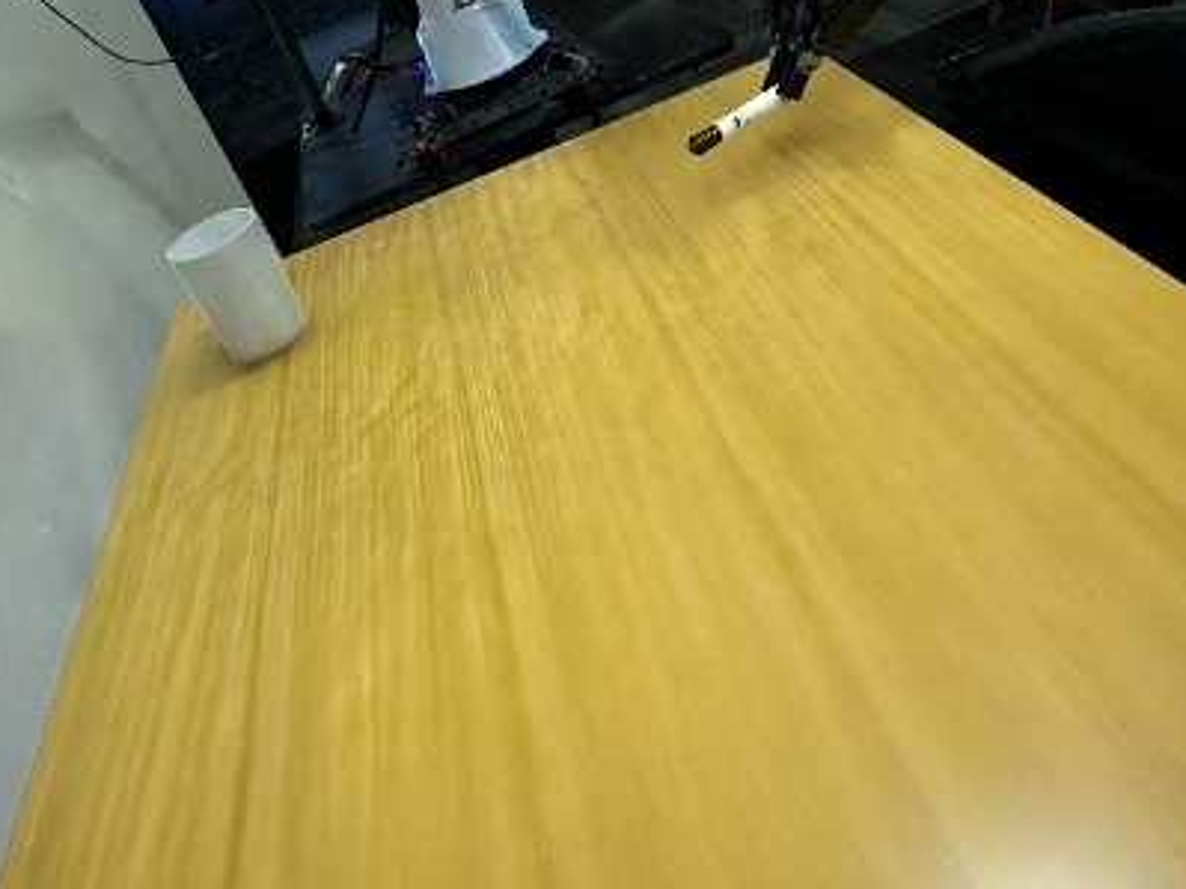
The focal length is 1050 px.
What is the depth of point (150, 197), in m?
1.793
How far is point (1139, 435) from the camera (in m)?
0.538
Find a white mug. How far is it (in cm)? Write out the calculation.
Position in the image: (263, 319)
Edge pixels: (203, 220), (271, 356)
Span in the image = sqrt((271 - 203)**2 + (356 - 220)**2) = 152 px
Real span ~ 14.7 cm
Distance = focal length * real span / span in the image = 1050 * 14.7 / 152 = 101.5 cm
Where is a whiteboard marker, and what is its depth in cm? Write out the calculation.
Position in the image: (735, 117)
Edge pixels: (720, 130), (779, 95)
Span in the image = sqrt((779 - 720)**2 + (130 - 95)**2) = 69 px
Real span ~ 5.9 cm
Distance = focal length * real span / span in the image = 1050 * 5.9 / 69 = 89.8 cm
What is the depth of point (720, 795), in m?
0.467
